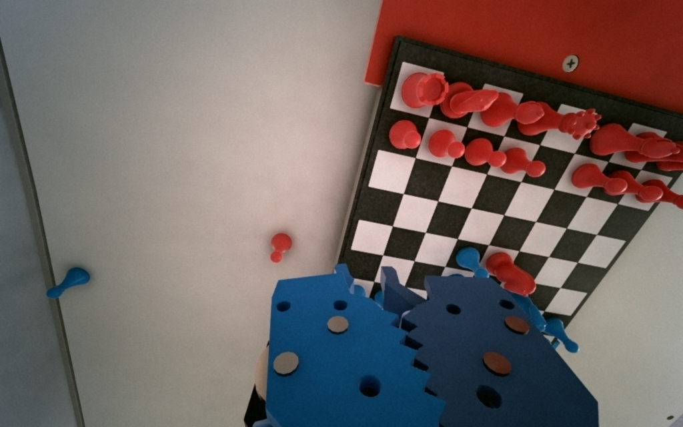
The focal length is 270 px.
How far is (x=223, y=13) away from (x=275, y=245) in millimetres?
132

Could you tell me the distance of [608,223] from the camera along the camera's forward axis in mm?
167

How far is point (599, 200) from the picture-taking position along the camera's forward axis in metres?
0.161

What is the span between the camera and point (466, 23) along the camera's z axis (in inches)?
5.09

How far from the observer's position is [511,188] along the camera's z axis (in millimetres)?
157

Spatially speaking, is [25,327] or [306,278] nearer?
[306,278]

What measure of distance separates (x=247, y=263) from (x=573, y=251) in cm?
22.3

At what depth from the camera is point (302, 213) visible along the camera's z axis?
0.181m

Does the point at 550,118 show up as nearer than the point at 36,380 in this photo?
Yes

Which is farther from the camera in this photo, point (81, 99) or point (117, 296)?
point (117, 296)

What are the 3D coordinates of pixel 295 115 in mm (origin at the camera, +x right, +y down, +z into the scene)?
(-27, -57, 157)

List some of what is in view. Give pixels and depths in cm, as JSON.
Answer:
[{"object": "red rook", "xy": [432, 94], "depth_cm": 11.5}, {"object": "blue pawn", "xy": [550, 328], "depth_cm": 19.5}, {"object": "red queen", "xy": [571, 123], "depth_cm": 11.1}, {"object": "red pawn", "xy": [281, 239], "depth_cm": 18.2}]

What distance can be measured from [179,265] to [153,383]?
13.8 centimetres

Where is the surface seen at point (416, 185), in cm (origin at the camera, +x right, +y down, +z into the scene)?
(4.4, -1.6, 15.5)

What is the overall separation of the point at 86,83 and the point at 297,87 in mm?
117

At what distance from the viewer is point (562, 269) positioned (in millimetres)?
181

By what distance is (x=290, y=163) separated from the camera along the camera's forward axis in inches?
6.60

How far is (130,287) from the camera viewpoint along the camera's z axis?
203 millimetres
